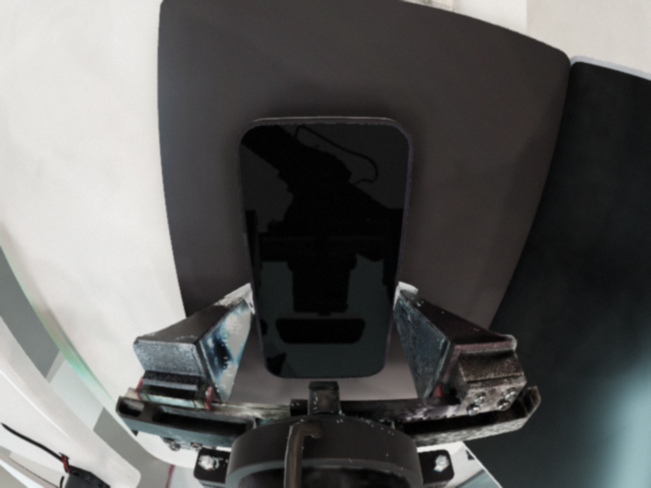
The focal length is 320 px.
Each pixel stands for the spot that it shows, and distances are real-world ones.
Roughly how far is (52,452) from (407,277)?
0.51m

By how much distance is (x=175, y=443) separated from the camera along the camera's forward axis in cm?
11.2

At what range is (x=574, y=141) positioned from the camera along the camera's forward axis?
0.451ft

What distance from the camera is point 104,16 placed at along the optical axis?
0.12 m

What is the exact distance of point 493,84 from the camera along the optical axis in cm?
13.6

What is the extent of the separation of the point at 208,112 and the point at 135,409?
143mm

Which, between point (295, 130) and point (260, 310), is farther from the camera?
point (260, 310)

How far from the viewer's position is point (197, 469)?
0.08 m

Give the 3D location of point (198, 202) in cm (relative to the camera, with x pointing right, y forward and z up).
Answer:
(-7.0, 16.7, 2.3)

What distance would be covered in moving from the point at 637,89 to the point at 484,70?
0.287 feet

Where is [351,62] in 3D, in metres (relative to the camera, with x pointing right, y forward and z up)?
(0.012, 0.134, 0.085)

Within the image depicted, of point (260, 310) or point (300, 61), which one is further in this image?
point (260, 310)

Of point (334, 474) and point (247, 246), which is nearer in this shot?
point (334, 474)

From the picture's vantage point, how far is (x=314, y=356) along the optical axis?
0.641 feet

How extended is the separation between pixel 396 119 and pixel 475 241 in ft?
0.29

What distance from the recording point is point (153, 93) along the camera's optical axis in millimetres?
152

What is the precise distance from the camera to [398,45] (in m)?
0.13
